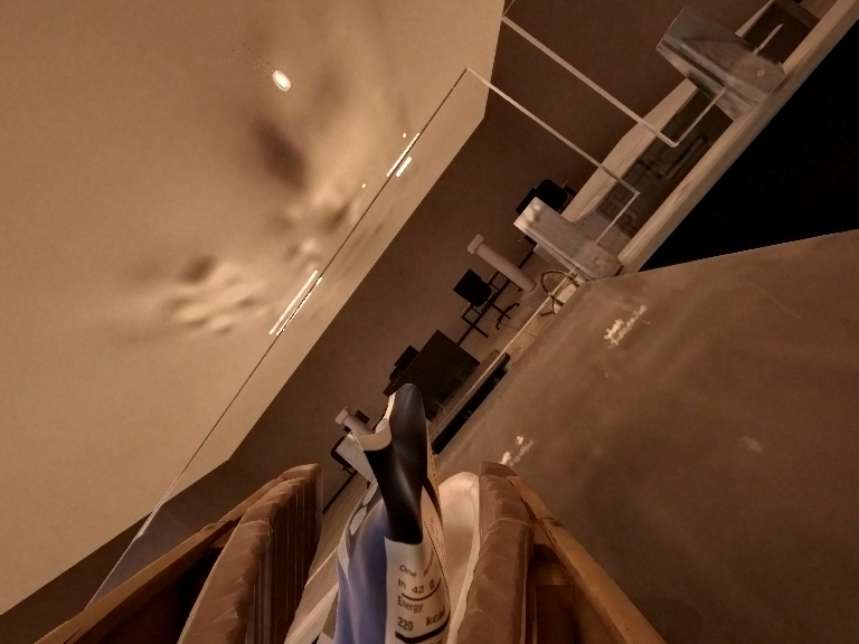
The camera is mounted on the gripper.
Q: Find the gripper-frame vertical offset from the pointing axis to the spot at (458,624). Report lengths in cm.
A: down 6.9
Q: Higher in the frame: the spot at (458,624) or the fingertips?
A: the fingertips
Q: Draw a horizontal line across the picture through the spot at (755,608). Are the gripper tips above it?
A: yes
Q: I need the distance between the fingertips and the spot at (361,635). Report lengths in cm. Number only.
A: 7.0
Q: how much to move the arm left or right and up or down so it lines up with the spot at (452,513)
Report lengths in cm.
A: right 3.0 / down 8.8
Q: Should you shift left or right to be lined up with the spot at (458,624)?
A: right
